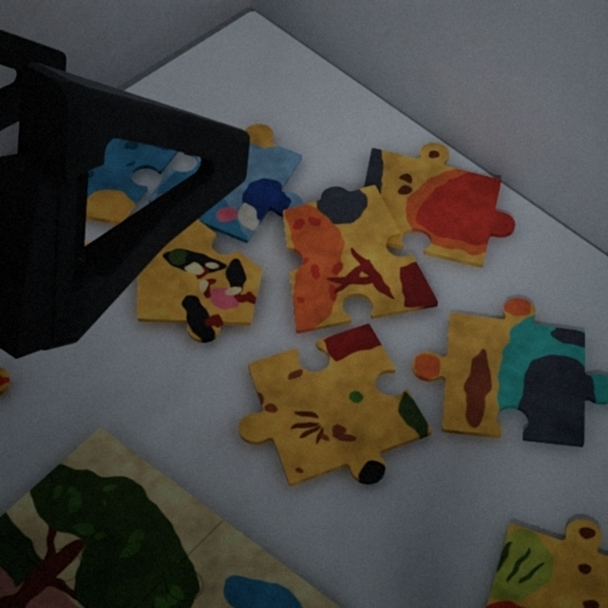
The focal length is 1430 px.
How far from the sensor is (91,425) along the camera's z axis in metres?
0.540

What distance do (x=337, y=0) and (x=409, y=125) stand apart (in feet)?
0.213

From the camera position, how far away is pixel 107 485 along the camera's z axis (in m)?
0.520

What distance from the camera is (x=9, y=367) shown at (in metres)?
0.556

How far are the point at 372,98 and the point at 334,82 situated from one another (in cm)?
2.0

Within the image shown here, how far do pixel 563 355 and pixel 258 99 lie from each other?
0.628 feet

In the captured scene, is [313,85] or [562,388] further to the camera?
[313,85]

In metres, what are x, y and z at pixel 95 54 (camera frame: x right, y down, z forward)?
(-0.093, -0.111, 0.636)

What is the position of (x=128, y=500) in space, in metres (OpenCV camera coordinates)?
(-0.063, 0.071, 0.516)

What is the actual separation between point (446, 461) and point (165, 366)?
11.5 centimetres

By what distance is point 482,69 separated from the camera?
59.7cm

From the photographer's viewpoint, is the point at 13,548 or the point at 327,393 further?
the point at 327,393

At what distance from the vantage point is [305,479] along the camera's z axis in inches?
20.65

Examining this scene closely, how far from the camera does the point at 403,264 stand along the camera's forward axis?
588 mm

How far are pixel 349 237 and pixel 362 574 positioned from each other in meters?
0.154

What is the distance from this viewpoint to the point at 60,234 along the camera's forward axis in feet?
1.095

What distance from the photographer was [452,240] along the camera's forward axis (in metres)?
0.599

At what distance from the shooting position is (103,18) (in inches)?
24.62

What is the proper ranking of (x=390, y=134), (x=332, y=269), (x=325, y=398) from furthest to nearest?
(x=390, y=134), (x=332, y=269), (x=325, y=398)

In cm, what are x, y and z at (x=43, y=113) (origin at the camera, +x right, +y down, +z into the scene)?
(-6.0, -4.4, 33.0)

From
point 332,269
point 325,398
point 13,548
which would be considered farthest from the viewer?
point 332,269

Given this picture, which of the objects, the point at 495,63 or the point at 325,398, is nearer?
the point at 325,398

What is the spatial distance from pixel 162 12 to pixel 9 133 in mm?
91
